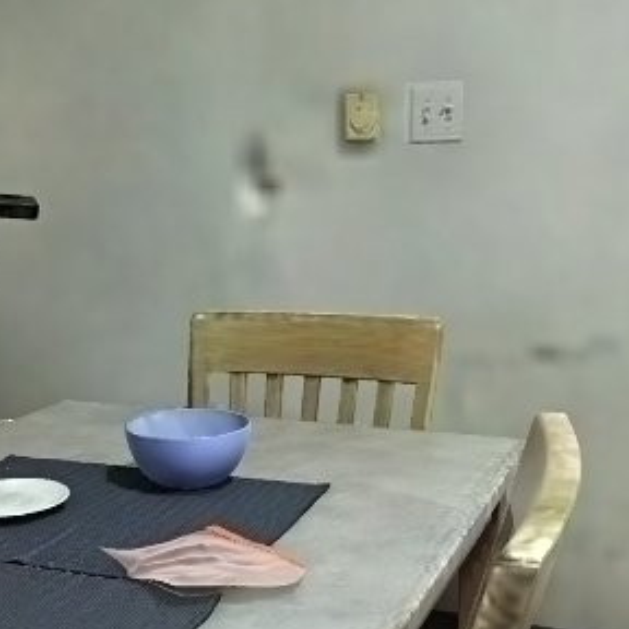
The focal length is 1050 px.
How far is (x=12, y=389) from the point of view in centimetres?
278.5

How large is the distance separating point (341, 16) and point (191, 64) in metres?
0.374

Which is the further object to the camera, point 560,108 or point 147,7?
point 147,7

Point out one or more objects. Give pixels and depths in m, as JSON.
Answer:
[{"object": "chair", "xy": [317, 333], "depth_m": 1.675}, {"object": "blue bowl", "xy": [167, 455], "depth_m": 1.163}, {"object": "white plate", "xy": [40, 492], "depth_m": 1.180}]

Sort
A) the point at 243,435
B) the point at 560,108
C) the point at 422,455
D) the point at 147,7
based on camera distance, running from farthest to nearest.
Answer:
the point at 147,7 → the point at 560,108 → the point at 422,455 → the point at 243,435

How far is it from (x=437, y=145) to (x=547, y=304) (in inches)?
16.01

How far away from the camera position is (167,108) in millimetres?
2498

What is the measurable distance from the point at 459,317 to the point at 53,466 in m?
1.200

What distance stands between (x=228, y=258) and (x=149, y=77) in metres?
0.458

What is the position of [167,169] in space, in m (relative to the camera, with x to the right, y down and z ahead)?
(-0.351, -0.340, 2.520)

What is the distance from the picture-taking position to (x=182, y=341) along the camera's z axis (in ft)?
8.425

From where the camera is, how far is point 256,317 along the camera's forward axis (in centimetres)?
170.9

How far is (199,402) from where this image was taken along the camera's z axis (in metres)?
1.706

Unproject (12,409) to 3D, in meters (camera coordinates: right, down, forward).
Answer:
(-0.822, 0.258, 2.795)

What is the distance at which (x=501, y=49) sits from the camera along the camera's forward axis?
2.202 metres

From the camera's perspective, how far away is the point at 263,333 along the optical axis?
1702 millimetres

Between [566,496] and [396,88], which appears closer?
[566,496]

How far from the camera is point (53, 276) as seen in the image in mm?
2683
